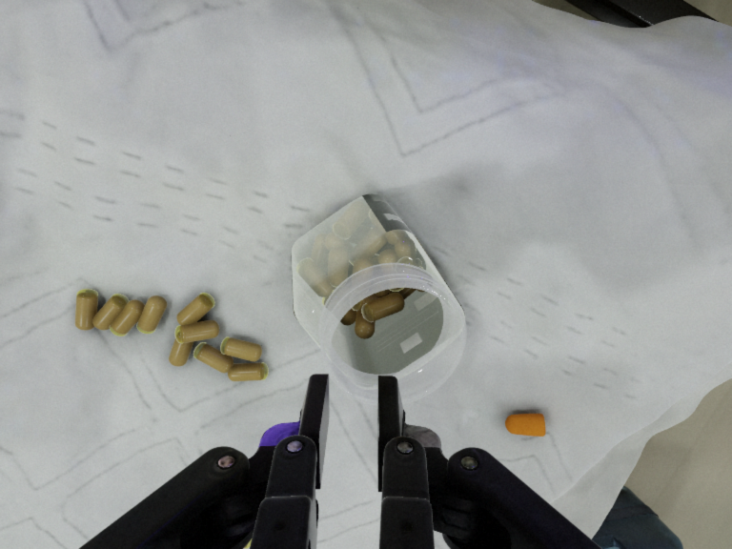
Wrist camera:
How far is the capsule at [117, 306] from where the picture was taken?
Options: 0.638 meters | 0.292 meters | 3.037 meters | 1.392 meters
0.292 meters

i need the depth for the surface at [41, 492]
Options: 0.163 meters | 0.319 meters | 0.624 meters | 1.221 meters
0.319 meters

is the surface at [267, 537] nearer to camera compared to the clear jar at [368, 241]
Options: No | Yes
Yes

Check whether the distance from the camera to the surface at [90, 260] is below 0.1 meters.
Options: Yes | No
No

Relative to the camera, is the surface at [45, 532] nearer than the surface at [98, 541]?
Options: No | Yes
No

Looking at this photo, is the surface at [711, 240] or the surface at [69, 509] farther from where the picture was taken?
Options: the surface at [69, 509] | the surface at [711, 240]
the surface at [69, 509]

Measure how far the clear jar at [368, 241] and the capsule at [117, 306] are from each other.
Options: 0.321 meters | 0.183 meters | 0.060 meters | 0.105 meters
0.183 meters

